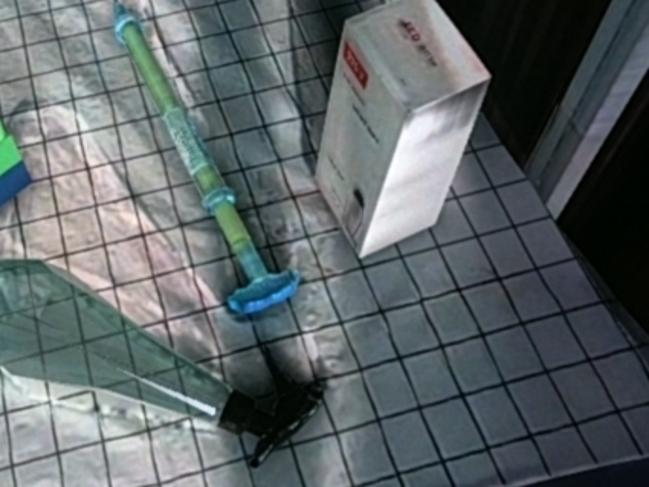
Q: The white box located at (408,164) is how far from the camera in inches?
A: 24.7 in
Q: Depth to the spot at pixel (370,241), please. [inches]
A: 28.5 in
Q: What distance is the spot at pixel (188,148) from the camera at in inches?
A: 30.2 in
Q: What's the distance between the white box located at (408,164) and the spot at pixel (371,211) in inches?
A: 2.6 in
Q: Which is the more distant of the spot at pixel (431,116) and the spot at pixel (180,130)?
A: the spot at pixel (180,130)
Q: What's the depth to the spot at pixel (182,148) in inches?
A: 30.4 in
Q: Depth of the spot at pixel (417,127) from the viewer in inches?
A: 23.0 in
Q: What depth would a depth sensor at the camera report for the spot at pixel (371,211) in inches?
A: 26.8 in
